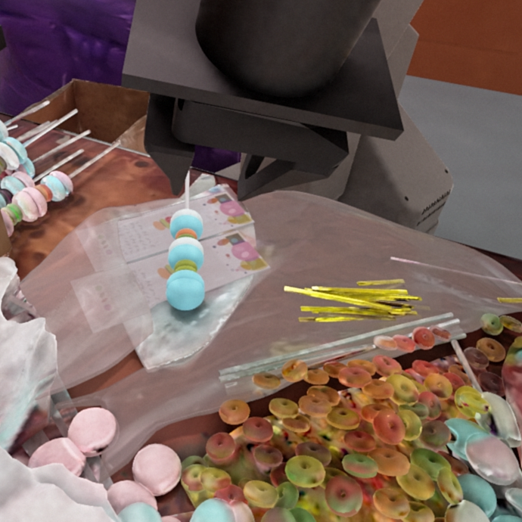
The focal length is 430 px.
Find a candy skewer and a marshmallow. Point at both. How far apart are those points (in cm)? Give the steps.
Candy skewer: pixel (25, 206), depth ~ 37.3 cm
Marshmallow: pixel (146, 470), depth ~ 22.0 cm
Offset in the image plane ~ 18.9 cm
Depth offset = 37.3 - 22.0 = 15.3 cm
Total distance = sqrt(offset in the image plane**2 + depth offset**2) = sqrt(18.9**2 + 15.3**2) = 24.3 cm
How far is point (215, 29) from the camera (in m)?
0.143
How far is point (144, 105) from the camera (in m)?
1.072
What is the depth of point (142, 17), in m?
0.156
